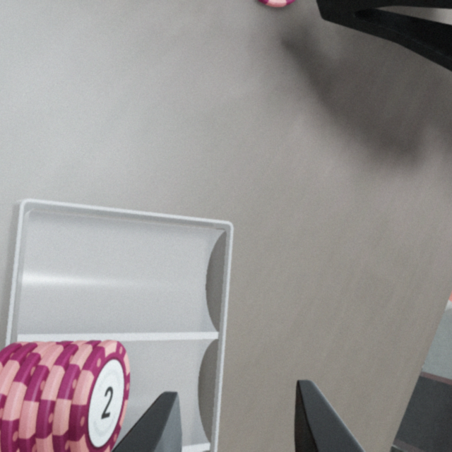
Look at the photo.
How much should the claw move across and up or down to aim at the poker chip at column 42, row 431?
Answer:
Left by 2.2 in, then down by 1.4 in
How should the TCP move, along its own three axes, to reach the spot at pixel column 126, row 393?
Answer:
Left by 1.7 in, then down by 2.2 in, then forward by 2.5 in
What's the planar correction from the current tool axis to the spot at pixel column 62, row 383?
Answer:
Left by 2.1 in, then down by 1.1 in
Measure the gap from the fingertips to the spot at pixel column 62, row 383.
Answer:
~2.8 in
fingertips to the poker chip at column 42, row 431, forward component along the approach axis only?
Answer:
~1.1 in
